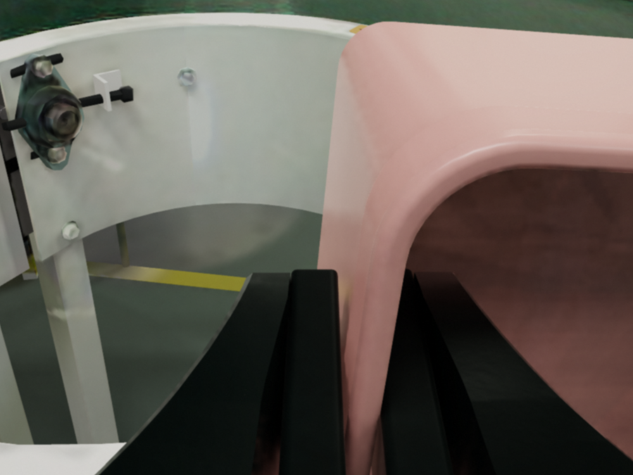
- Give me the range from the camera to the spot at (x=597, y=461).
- 2.8 inches
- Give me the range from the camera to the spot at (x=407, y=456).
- 3.2 inches
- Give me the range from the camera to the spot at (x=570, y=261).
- 7.7 inches
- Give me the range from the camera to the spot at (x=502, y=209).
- 7.3 inches
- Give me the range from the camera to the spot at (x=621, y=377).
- 8.5 inches
